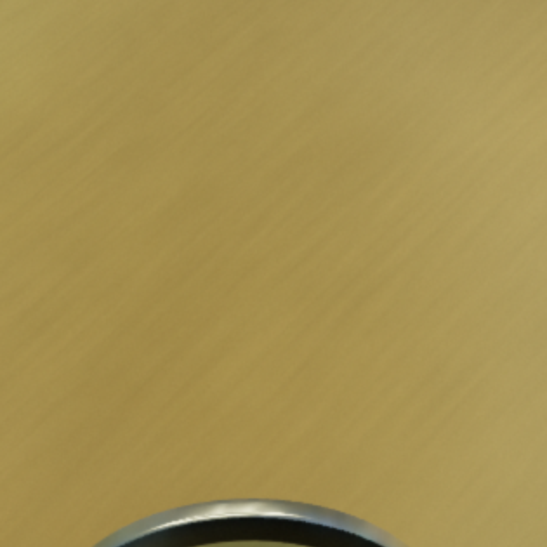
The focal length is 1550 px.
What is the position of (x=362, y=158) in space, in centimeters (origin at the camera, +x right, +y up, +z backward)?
(1.6, 2.0, -27.8)

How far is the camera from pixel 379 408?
243 mm

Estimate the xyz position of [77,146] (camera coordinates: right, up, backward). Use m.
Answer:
(-0.035, 0.023, -0.281)

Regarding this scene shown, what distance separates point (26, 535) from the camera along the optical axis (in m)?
0.228

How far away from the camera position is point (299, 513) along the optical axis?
13.4 centimetres

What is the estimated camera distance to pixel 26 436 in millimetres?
240

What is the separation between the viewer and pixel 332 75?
29.2cm

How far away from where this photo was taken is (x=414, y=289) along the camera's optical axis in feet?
0.849

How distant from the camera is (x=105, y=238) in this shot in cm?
26.7

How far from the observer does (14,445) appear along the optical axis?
23.9 cm

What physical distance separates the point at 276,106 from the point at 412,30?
3.3 centimetres

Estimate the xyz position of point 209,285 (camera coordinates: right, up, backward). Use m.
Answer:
(-0.011, -0.002, -0.260)

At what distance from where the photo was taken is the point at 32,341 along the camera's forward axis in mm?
252
